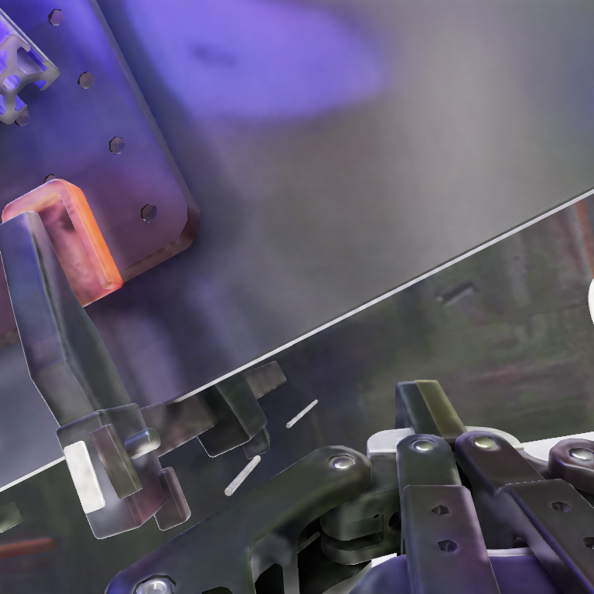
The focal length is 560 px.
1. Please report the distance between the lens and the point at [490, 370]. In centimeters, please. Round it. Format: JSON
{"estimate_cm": 93}
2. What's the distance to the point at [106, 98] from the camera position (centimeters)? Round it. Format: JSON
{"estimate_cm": 18}
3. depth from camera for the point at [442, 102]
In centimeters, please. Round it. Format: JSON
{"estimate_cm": 18}
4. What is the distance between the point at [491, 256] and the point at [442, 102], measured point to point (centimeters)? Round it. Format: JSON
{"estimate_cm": 81}
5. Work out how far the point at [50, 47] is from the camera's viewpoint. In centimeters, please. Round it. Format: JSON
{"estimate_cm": 19}
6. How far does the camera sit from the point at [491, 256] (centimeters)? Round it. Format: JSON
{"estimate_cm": 94}
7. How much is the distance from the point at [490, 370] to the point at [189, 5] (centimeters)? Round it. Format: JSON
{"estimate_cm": 84}
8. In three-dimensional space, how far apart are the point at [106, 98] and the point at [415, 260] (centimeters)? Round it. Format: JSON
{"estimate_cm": 11}
